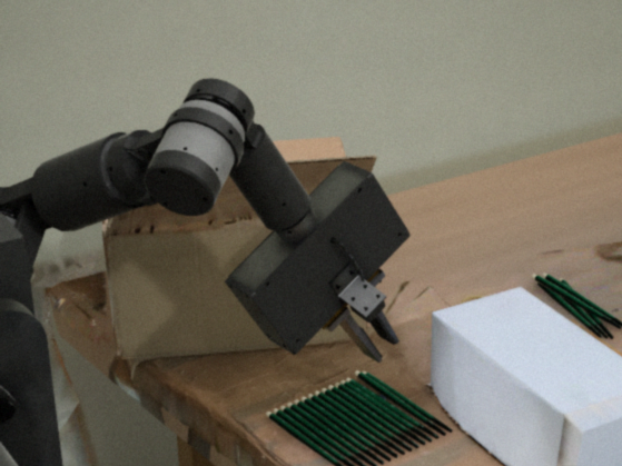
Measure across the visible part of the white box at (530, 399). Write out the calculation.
Actual size: about 15.2 cm
Opposite edges: (493, 454), (580, 328)
Size in pixels = sqrt((580 - 493)^2 + (454 - 328)^2) = 153 px
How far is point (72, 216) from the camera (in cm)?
135.3
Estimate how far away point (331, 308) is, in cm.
140.9
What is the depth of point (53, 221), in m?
1.368
